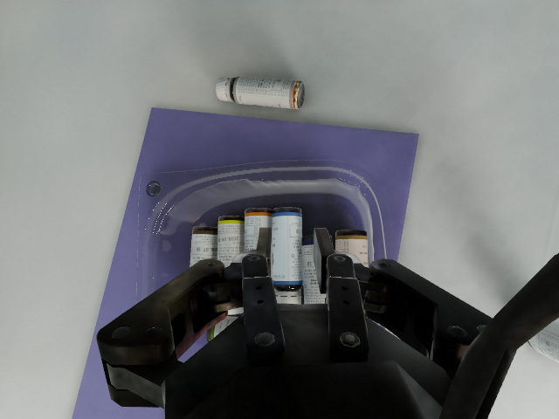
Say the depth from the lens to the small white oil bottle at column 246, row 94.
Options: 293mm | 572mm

293mm

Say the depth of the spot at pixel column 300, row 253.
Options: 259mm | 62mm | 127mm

259mm

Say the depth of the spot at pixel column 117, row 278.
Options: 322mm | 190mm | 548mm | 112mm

322mm

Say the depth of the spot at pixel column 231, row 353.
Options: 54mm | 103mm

103mm

